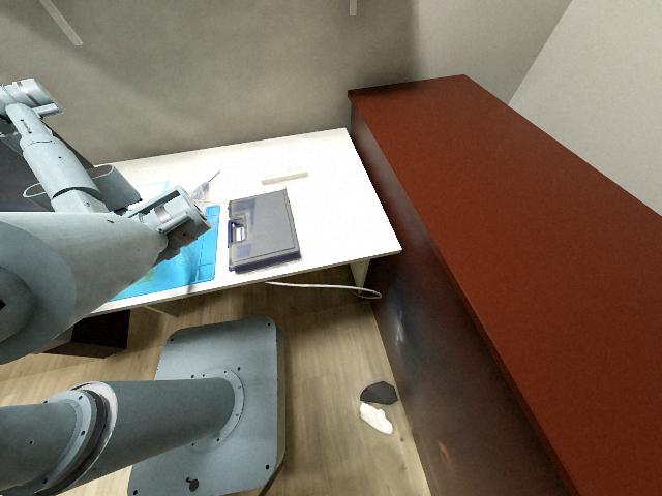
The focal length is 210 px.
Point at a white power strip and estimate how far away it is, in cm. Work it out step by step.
Position in the image: (302, 168)
Edges: (260, 179), (307, 170)
Size in pixels = √((307 - 260)² + (179 - 170)²) = 48 px
True size ≈ 17.7 cm
Distance from the camera = focal length × true size / size in pixels = 210 × 17.7 / 48 = 77.4 cm
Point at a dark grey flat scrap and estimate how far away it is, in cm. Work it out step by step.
Position in the image: (383, 397)
Edges: (363, 390), (397, 394)
Size in pixels = √((397 - 363)² + (394 - 390)²) = 34 px
True size ≈ 17.1 cm
Distance from the camera = focal length × true size / size in pixels = 210 × 17.1 / 34 = 105.6 cm
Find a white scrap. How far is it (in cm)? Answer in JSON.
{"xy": [377, 415], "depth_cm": 102.6}
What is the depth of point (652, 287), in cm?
39.9
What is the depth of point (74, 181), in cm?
31.3
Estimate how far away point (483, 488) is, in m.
0.500
